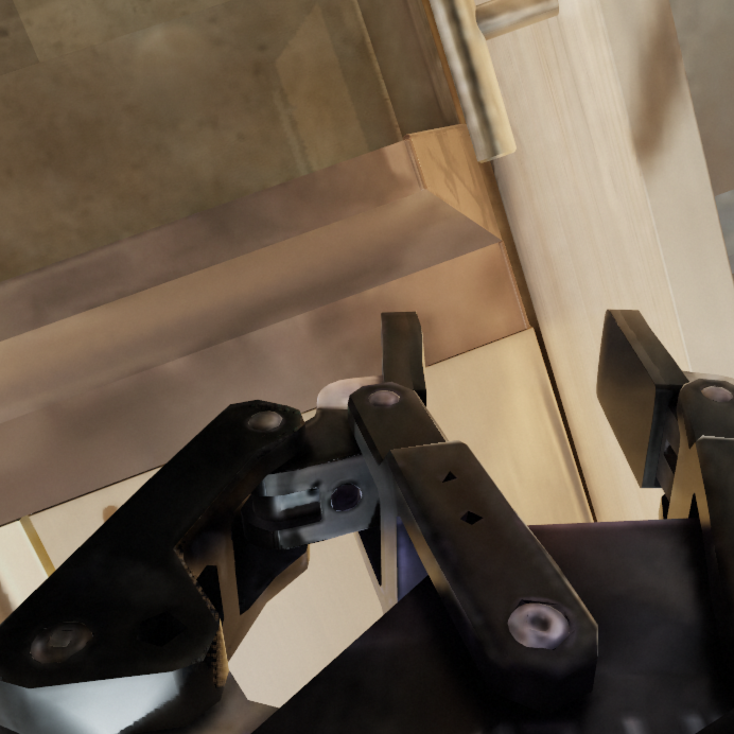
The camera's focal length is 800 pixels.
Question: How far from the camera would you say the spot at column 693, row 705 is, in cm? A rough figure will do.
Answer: 8 centimeters

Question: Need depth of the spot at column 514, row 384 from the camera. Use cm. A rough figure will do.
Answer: 60 centimeters

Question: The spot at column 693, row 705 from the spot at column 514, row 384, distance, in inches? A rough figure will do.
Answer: 21 inches

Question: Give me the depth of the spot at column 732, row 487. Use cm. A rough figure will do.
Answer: 10 centimeters

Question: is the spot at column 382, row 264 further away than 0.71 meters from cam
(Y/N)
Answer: N

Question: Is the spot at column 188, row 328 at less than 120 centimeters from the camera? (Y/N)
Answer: Y

